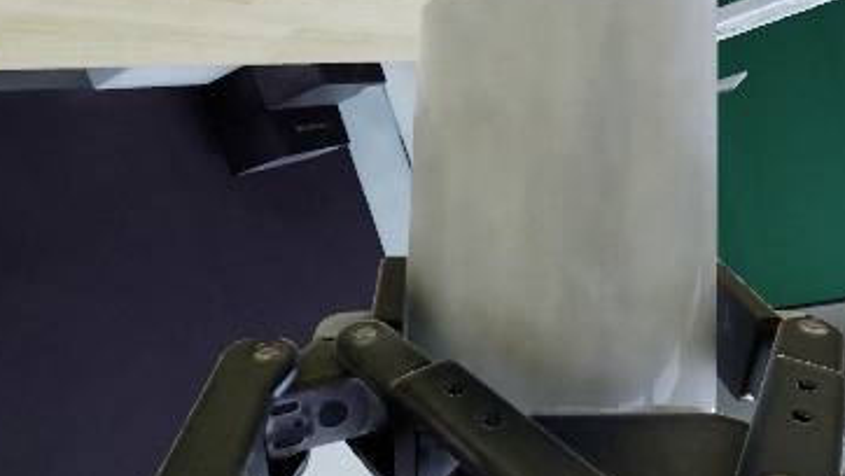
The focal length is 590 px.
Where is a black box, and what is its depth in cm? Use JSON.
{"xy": [250, 150], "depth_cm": 92.3}
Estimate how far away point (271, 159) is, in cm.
91.3
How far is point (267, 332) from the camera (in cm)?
99.1
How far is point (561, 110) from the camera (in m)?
0.11
